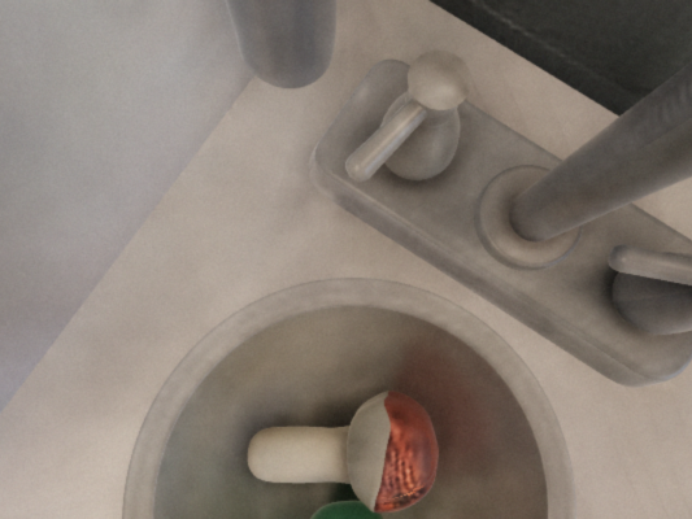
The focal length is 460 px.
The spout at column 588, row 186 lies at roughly 11 centimetres from the camera.
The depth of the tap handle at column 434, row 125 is 13 centimetres.
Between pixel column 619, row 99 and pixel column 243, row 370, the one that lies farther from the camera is pixel column 619, row 99.
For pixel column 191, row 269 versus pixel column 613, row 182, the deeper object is pixel column 191, row 269.
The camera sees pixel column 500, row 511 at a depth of 19 centimetres.
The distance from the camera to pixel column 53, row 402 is 17 centimetres.
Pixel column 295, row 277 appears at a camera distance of 18 centimetres.
